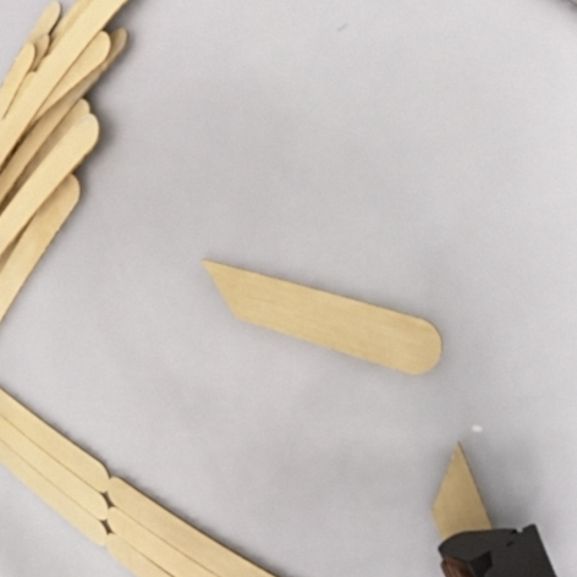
Input: the depth at pixel (159, 15) in cm?
Output: 18.6
Input: Pixel (285, 474) vs pixel (25, 254): is the first one nearer the camera?
Output: Yes
Input: how far away is pixel (396, 413) from pixel (285, 474)
In cm, please.
Output: 4.9
Input: From this vantage point, how far off is pixel (339, 510) in cm?
Output: 16.1
